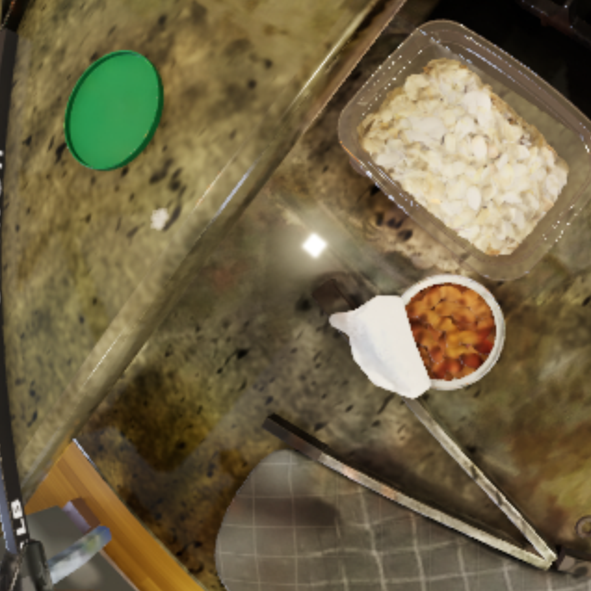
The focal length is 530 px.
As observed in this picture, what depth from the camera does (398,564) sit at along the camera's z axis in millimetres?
423

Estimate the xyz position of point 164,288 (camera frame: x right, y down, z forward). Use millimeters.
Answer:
(-81, -2, 326)

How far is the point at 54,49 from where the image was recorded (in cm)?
36.1

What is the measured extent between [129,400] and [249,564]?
0.666ft

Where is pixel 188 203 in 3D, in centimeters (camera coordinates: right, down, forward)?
(-6.4, -5.4, 31.2)

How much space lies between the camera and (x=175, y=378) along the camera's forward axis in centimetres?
51.6

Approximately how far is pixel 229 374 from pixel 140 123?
0.255 metres

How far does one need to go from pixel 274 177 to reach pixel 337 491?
11.31 inches

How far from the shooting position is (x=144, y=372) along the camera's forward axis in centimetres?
52.9

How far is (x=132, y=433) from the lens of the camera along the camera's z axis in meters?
0.535

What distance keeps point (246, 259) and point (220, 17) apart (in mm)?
232

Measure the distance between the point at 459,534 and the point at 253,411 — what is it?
0.211 meters

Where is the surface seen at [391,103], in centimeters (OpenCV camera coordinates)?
(7.6, -15.0, 39.4)

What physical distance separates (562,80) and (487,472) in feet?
1.096

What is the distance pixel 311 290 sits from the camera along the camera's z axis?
467 mm

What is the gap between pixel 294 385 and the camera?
1.552 ft

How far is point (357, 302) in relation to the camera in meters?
0.453

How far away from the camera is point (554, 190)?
38.1 cm
